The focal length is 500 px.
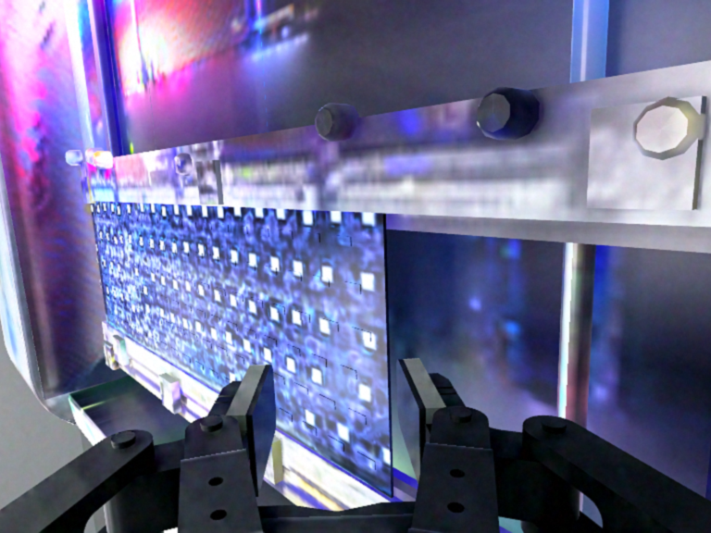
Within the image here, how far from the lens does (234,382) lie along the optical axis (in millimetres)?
150

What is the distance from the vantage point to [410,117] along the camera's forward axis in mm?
170

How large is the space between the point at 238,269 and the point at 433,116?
0.153 metres

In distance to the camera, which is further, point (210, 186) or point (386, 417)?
point (210, 186)

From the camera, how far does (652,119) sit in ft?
0.379

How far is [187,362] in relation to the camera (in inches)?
13.73

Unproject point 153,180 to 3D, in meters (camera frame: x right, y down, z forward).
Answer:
(-0.139, -0.059, 0.333)

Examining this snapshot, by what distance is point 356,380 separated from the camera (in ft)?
0.713

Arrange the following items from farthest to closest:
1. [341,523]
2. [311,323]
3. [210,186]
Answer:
1. [210,186]
2. [311,323]
3. [341,523]

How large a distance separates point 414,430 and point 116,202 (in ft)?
1.184

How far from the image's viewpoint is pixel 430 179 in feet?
0.551

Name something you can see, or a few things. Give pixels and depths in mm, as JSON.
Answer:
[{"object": "metal rail", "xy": [706, 168], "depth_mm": 115}]

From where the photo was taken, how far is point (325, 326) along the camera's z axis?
0.742 ft

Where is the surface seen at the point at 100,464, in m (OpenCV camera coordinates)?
(-0.052, 0.040, 0.098)

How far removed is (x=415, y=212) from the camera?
0.175 m

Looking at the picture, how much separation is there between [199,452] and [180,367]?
0.915ft

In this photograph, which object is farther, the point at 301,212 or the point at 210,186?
the point at 210,186
